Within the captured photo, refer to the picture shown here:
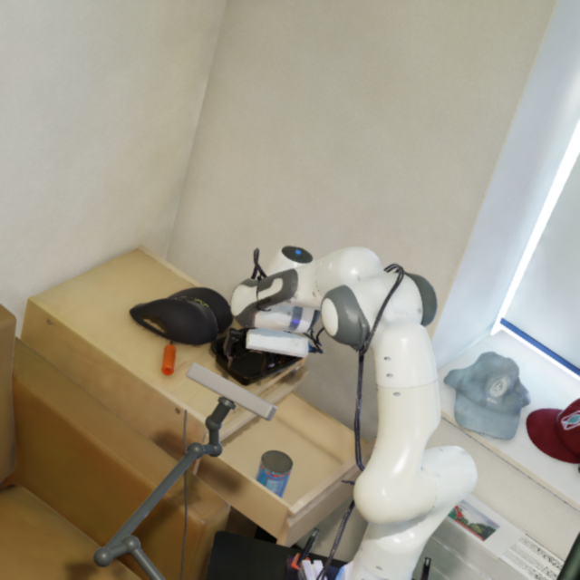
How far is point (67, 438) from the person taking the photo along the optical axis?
3.40m

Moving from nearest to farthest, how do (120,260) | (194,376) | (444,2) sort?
(194,376), (444,2), (120,260)

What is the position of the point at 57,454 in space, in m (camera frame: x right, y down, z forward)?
(-0.521, 0.369, 3.443)

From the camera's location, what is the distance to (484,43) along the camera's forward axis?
3200 mm

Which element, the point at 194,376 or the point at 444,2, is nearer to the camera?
the point at 194,376

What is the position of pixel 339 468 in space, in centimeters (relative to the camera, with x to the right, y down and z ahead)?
(11.3, 40.8, 350.5)

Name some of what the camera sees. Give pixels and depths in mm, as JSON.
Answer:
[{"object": "dark navy cap", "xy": [190, 324], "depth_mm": 3569}, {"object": "blue cap", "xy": [478, 401], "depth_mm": 3582}, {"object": "orange screwdriver", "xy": [168, 357], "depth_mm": 3521}]

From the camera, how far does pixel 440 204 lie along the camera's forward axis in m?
3.41

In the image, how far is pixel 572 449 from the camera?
11.679 ft

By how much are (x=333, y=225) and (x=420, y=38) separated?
0.54 m

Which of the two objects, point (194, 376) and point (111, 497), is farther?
point (111, 497)

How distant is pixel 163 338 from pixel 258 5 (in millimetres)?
805

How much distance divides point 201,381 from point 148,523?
2.274 ft

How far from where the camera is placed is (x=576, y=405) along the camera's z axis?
360.7 cm

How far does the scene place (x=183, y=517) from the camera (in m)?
3.24

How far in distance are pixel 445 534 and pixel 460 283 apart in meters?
0.58

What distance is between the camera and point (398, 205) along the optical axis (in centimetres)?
348.6

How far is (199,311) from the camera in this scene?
3.60m
